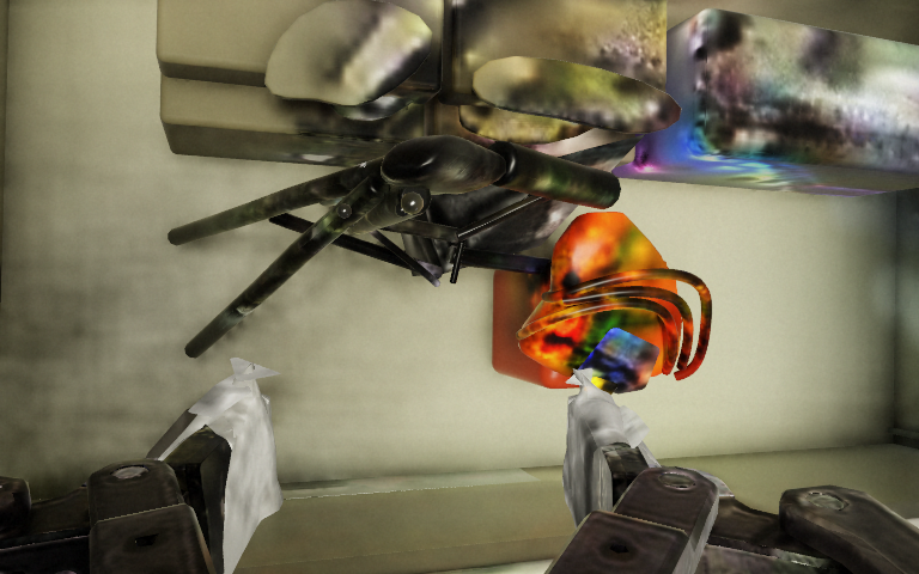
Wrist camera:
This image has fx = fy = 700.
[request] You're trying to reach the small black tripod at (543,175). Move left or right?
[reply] right
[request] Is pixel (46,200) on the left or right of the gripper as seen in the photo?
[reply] left
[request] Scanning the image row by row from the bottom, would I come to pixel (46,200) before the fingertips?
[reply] no
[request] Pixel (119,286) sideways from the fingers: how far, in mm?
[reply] left 184 mm
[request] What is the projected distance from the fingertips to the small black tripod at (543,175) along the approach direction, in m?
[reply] 0.107 m
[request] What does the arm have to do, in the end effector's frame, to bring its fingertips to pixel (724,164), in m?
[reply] right 0.170 m; up 0.062 m; forward 0.280 m
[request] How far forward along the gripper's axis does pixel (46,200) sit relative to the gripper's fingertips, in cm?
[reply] 22.6 cm
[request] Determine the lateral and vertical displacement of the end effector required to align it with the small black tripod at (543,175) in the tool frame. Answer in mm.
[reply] right 38 mm; up 55 mm
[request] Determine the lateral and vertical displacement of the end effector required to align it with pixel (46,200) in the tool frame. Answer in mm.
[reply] left 218 mm; up 42 mm
